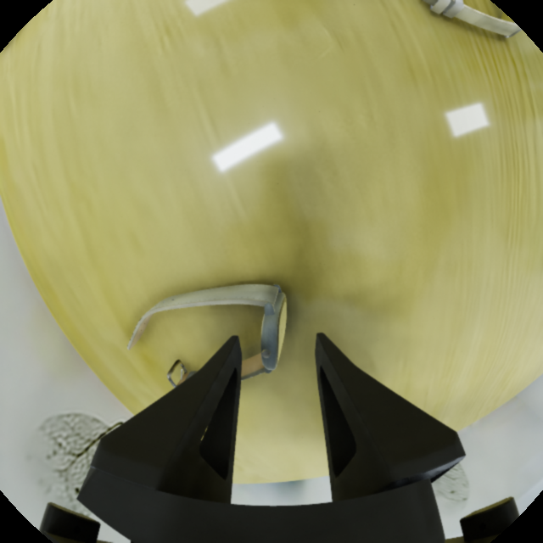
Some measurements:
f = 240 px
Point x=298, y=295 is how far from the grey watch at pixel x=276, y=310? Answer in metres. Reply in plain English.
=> My estimate is 0.028 m.
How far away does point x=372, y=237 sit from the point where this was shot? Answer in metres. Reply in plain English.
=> Looks like 0.109 m.
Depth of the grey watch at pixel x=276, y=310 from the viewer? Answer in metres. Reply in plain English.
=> The depth is 0.098 m.
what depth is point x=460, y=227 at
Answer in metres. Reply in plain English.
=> Close to 0.104 m.
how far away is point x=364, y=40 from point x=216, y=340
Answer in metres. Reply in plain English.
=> I'd say 0.180 m.
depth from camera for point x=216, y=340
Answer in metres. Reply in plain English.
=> It's about 0.136 m away.
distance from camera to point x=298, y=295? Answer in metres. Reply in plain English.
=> I'd say 0.122 m.
